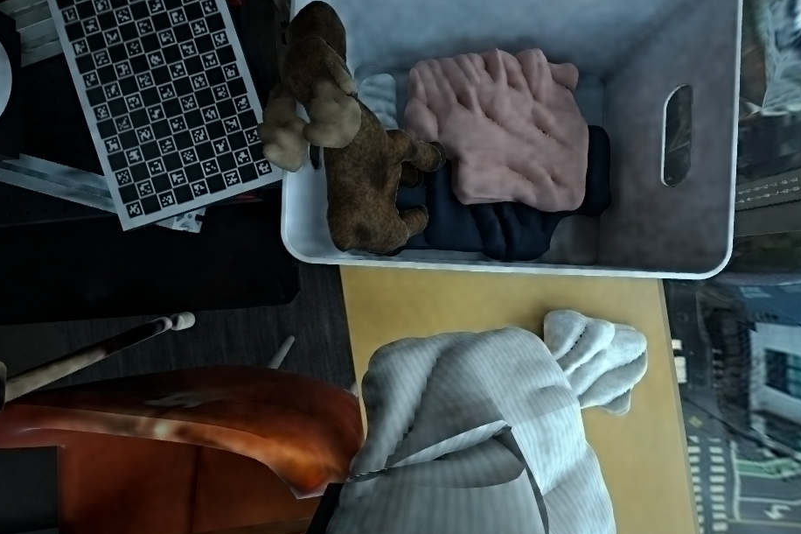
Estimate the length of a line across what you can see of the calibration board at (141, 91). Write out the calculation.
True size ~ 20.2 cm
Edges: (83, 111), (246, 57)
Size in pixels = sqrt((246 - 83)**2 + (111 - 57)**2) = 172 px
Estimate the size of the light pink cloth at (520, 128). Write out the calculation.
True size ~ 22.2 cm
Edges: (406, 127), (588, 130)
Size in pixels = sqrt((588 - 406)**2 + (130 - 127)**2) = 182 px
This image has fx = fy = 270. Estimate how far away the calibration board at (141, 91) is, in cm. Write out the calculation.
Depth = focal length * true size / size in pixels = 270 * 20.2 / 172 = 31.7 cm
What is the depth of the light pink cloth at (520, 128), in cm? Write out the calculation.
Depth = focal length * true size / size in pixels = 270 * 22.2 / 182 = 32.9 cm
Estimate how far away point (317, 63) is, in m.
0.181
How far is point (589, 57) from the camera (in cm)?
34.6
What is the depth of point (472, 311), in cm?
38.4
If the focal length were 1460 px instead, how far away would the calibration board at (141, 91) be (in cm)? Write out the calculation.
Depth = focal length * true size / size in pixels = 1460 * 20.2 / 172 = 171.5 cm
